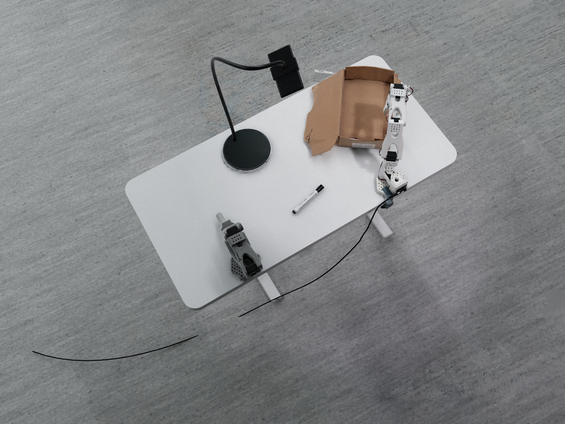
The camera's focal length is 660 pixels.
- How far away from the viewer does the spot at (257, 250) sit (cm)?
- 225 cm
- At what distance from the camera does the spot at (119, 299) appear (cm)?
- 298 cm
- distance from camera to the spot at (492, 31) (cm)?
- 353 cm
